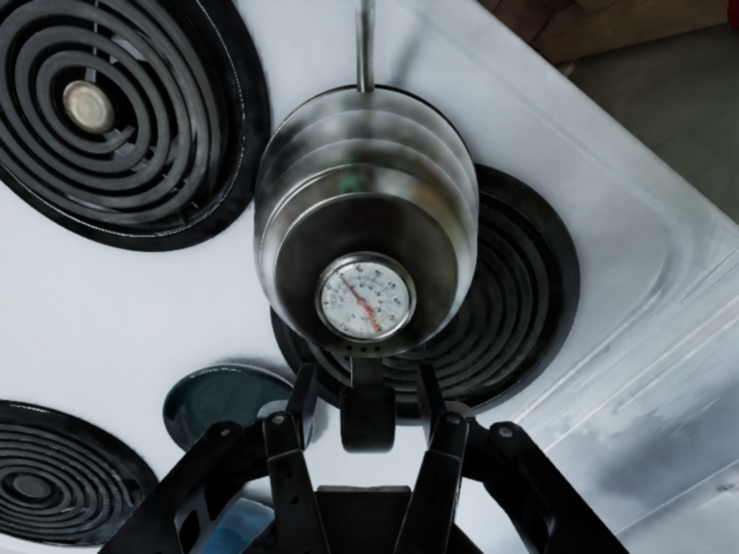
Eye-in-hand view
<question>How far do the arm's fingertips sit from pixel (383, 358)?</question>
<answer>10.3 cm.</answer>
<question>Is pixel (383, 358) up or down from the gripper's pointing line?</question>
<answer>Down.</answer>
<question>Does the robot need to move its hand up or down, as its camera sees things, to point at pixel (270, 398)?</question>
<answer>Down.</answer>
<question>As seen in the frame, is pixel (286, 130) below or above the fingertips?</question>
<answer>Above.</answer>
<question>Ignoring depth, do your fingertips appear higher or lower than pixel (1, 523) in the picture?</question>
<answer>Higher.</answer>
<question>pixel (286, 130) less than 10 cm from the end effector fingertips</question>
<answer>No.</answer>
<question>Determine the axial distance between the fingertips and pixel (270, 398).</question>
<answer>10.2 cm.</answer>
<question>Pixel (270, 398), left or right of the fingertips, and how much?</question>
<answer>Left by 8.8 cm.</answer>
